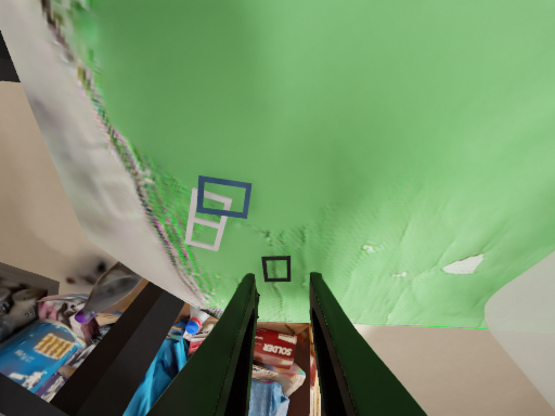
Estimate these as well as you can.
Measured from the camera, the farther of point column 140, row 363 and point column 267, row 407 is point column 267, row 407.
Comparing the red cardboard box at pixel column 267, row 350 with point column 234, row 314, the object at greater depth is the red cardboard box at pixel column 267, row 350.
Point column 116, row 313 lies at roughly 21 inches from the camera.
